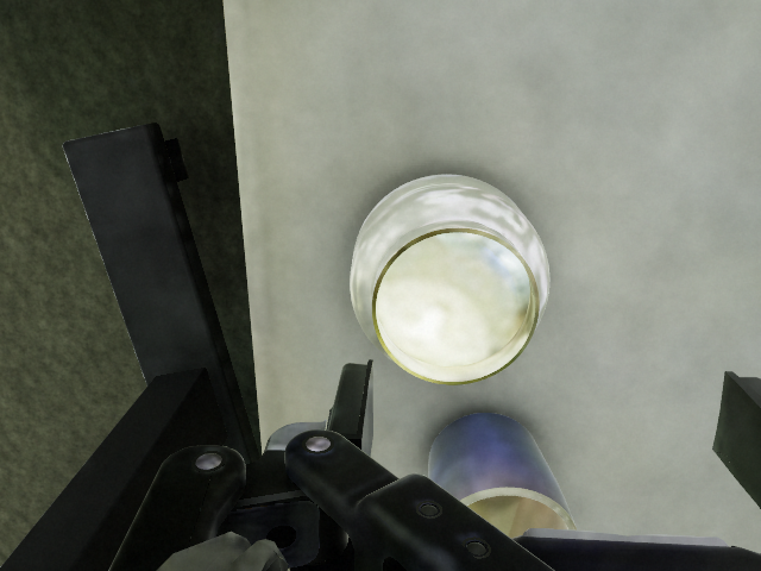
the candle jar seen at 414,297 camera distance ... 23.6cm
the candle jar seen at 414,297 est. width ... 7.7cm
